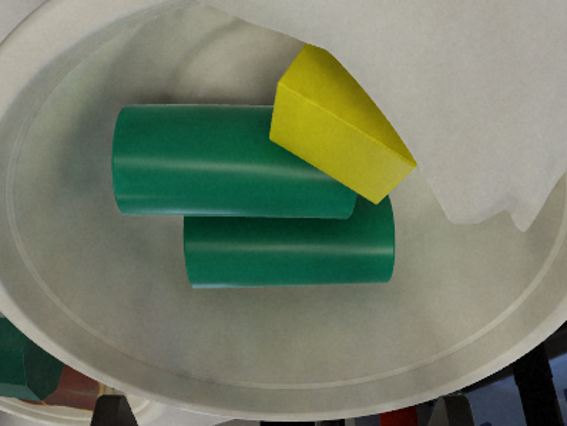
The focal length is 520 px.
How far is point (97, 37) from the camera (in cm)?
7.4
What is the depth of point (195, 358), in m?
0.17
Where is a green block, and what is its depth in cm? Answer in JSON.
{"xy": [194, 165], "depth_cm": 12.1}
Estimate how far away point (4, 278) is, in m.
0.11
